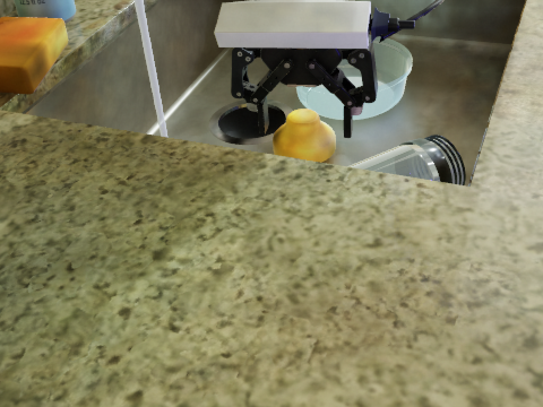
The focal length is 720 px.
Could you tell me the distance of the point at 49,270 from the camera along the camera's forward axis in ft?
1.440

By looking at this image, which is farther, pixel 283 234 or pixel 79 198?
pixel 79 198

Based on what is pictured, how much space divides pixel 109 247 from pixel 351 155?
39.4 cm

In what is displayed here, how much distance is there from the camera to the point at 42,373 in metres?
0.375

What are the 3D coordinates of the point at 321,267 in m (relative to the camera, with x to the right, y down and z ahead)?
(0.029, 0.038, 0.425)

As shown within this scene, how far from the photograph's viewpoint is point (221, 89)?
927 mm

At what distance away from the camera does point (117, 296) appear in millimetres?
417

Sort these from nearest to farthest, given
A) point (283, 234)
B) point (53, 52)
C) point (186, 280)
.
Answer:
point (186, 280) → point (283, 234) → point (53, 52)

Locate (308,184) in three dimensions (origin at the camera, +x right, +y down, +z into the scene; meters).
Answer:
(0.025, -0.013, 0.490)

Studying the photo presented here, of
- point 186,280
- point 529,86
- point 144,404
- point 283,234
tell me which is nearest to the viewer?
point 144,404

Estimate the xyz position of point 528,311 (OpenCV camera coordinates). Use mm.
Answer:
(136, 57, 388)

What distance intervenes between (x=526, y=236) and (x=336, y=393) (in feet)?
0.529

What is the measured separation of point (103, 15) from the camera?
75.2 centimetres

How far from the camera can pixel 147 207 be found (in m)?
0.483

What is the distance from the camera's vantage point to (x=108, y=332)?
39.5cm

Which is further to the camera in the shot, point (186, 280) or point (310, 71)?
point (310, 71)

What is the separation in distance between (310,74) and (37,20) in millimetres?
273

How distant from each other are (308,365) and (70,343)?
13.1 cm

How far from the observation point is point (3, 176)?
0.524 meters

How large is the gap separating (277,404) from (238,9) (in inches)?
15.60

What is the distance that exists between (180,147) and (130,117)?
11.24 inches

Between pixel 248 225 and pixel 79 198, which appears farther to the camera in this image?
pixel 79 198

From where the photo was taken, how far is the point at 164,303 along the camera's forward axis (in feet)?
1.345
